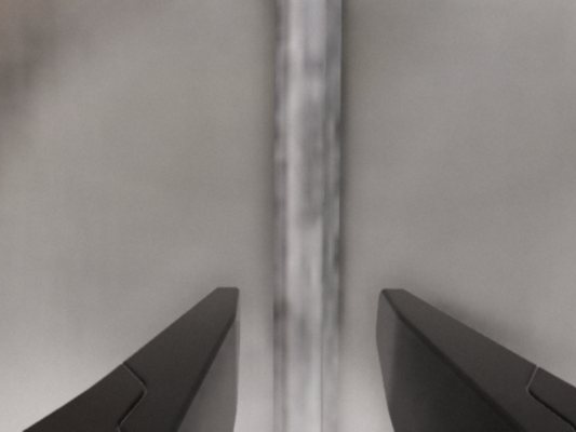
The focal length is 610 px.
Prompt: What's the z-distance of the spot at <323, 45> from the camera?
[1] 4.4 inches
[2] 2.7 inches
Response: 1

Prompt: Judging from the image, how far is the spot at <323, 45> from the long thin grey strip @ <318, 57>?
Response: 0.1 inches

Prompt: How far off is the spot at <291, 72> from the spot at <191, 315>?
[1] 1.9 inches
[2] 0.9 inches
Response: 1

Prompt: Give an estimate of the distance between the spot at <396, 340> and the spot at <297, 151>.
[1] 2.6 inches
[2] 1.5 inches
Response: 2

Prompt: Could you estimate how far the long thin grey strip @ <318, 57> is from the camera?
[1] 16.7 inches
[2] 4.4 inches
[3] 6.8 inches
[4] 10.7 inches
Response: 2

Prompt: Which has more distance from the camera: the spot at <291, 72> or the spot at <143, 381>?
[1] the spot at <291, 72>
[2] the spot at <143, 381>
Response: 1

